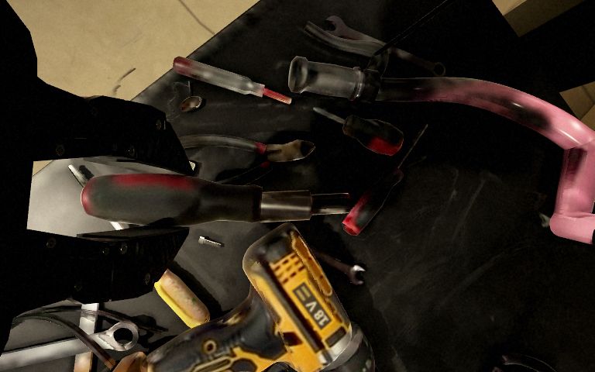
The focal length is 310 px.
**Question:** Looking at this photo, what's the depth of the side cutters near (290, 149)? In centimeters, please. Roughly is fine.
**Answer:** 30

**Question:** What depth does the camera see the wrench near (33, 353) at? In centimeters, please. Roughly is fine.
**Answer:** 26

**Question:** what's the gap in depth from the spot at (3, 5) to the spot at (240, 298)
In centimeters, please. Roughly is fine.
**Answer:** 24

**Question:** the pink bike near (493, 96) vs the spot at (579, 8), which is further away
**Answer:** spot at (579, 8)

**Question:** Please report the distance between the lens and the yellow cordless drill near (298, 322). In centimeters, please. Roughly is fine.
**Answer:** 25

